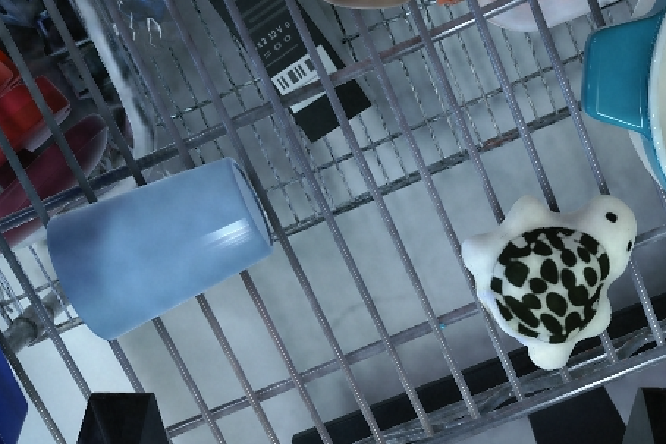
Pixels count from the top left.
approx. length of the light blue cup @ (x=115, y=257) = 7.5 cm.
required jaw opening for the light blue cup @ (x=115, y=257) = 4.3 cm.
